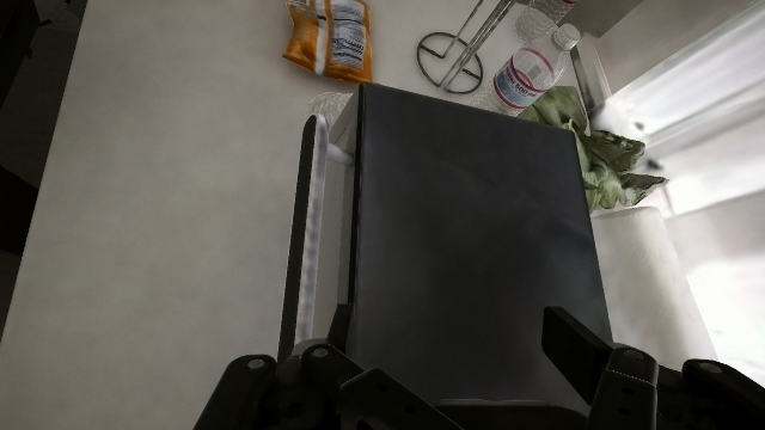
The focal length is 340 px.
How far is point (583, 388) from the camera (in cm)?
12.3
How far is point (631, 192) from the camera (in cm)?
54.3
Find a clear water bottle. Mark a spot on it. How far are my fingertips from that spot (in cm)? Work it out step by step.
Where the fingertips would meet: at (442, 313), depth ~ 16.7 cm
Clear water bottle: at (519, 88), depth ~ 43.0 cm
Ahead = object depth - fingertip depth = 43.0 - 16.7 = 26.3 cm
Right of the fingertips ~ 14.3 cm
Down from the fingertips ~ -20.7 cm
Straight-line distance = sqrt(ahead**2 + right**2 + down**2) = sqrt(26.3**2 + 14.3**2 + (-20.7)**2) = 36.4 cm
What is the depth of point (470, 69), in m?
0.596
